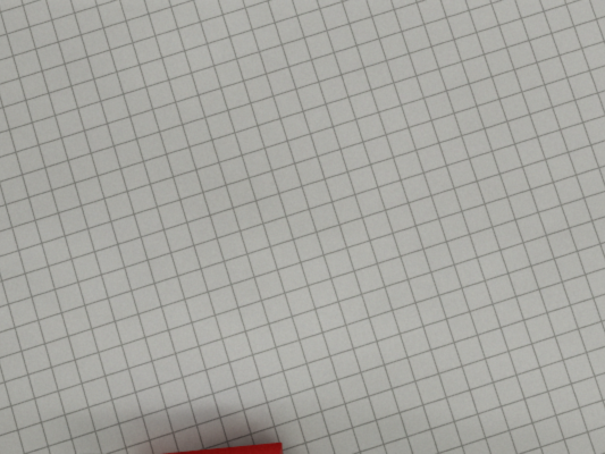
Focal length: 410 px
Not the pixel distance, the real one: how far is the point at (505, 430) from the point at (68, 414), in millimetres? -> 142
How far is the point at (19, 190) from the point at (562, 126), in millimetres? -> 183
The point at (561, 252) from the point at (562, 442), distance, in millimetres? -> 61
